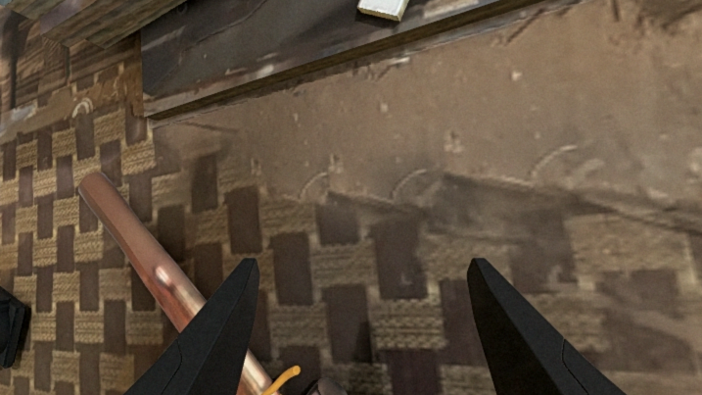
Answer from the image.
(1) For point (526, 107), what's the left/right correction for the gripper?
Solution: 9.1 cm right
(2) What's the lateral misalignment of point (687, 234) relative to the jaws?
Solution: 14.7 cm right
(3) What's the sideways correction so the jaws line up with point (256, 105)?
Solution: 7.3 cm left
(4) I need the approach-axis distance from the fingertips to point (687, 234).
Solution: roughly 3.1 cm
